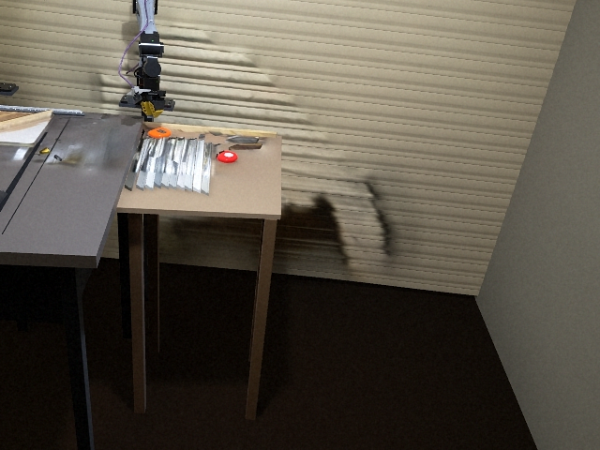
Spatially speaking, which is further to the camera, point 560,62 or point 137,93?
point 560,62

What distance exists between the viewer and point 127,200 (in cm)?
198.7

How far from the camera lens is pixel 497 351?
3015mm

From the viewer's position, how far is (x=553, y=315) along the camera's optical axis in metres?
2.500

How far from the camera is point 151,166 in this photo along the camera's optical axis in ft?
7.106

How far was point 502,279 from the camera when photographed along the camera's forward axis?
3.029 metres

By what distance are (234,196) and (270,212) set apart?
5.69 inches

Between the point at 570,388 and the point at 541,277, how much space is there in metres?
0.488

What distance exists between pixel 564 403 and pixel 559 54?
4.585ft

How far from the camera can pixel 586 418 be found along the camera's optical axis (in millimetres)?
2208

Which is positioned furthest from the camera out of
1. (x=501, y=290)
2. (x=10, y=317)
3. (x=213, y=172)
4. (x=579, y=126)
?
(x=501, y=290)

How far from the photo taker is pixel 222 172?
2.220 m

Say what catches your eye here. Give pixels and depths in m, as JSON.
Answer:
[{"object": "silver moulding", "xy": [192, 142], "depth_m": 2.359}, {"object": "light tan table", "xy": [235, 193], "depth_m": 2.100}, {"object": "plywood board", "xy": [26, 136], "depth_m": 2.170}]

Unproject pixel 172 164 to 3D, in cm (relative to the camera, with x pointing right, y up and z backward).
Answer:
(-43.8, 20.9, -219.6)

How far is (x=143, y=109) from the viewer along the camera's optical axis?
7.656 ft

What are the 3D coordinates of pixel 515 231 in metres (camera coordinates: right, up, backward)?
(0.989, -0.028, -2.926)

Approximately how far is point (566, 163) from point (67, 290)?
1.891 meters

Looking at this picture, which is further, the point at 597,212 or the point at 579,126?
the point at 579,126
